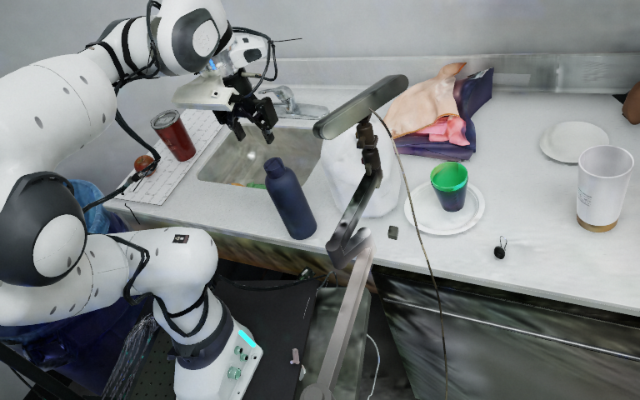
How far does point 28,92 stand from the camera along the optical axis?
0.532m

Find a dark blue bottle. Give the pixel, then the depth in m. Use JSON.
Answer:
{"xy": [292, 200], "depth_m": 1.098}

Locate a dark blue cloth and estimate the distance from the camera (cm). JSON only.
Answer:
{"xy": [465, 93], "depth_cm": 126.3}

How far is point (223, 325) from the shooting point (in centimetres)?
97.6

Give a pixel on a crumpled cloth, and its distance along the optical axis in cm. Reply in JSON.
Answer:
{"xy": [425, 96], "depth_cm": 132.1}

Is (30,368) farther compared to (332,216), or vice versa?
(332,216)

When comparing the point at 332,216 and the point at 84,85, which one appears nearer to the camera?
the point at 84,85

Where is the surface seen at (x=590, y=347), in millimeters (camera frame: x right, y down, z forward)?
(540, 294, 993)

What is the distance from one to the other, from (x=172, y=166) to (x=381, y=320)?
1.010 meters

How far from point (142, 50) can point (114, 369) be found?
77.8cm

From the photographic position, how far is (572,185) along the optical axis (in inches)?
42.45

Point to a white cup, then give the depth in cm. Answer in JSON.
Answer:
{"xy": [596, 185], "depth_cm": 89.0}

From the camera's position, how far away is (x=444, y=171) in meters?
1.107

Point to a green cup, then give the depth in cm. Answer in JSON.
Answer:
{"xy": [448, 173], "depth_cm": 111.1}

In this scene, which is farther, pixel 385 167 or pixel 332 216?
pixel 332 216

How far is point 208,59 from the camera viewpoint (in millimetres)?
794

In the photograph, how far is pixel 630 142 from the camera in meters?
1.114

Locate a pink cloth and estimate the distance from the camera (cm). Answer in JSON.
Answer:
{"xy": [457, 132], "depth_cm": 123.1}

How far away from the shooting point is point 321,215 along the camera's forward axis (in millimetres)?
1230

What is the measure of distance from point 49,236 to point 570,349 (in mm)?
996

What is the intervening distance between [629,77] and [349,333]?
3.218 feet

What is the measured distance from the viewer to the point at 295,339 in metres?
1.055

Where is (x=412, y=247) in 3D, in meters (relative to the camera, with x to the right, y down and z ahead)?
(0.201, 0.103, 1.085)
